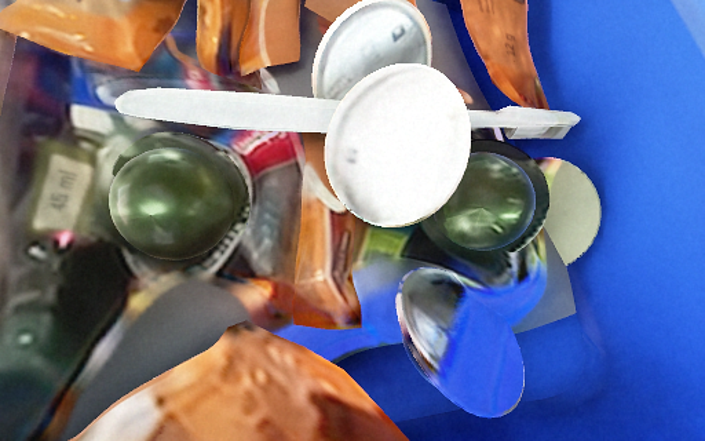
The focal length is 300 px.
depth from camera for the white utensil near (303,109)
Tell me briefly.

Roughly 11.9 cm from the viewpoint.

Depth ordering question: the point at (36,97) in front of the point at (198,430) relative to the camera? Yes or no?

No

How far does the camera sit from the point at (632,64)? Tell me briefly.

12.4 cm, roughly.

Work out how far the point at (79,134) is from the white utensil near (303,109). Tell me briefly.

Best guess: 8.9 cm.

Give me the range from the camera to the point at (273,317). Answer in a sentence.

The point at (273,317) sits about 11.6 cm away.

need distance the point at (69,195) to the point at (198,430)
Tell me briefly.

About 9.9 cm apart.

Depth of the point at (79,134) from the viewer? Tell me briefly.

Around 11.9 cm.

